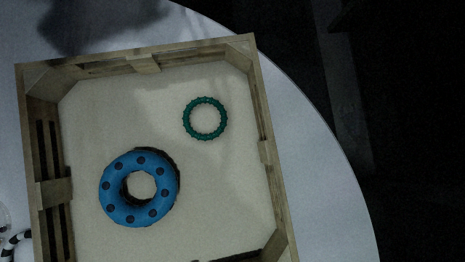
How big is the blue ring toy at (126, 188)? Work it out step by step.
Physical size ≈ 9.4 cm
Opposite edges: (98, 188), (178, 188)
Apparent size = 178 - 98 = 80 px
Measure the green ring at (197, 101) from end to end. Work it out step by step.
Physical size ≈ 6.1 cm
Opposite edges: (183, 123), (226, 114)
Apparent size = √((226 - 183)² + (123 - 114)²) = 44 px
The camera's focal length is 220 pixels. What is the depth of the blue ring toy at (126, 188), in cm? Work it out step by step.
Distance = focal length · physical size / apparent size = 220 · 9.4 / 80 = 25.9 cm
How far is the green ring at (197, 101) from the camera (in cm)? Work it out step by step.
Distance = focal length · physical size / apparent size = 220 · 6.1 / 44 = 30.5 cm
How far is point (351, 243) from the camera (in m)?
0.312
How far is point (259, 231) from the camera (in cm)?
30.0
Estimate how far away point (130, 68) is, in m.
0.292
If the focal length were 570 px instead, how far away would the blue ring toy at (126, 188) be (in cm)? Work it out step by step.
Distance = focal length · physical size / apparent size = 570 · 9.4 / 80 = 67.0 cm
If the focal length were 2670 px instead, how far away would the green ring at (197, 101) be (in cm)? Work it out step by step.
Distance = focal length · physical size / apparent size = 2670 · 6.1 / 44 = 370.2 cm
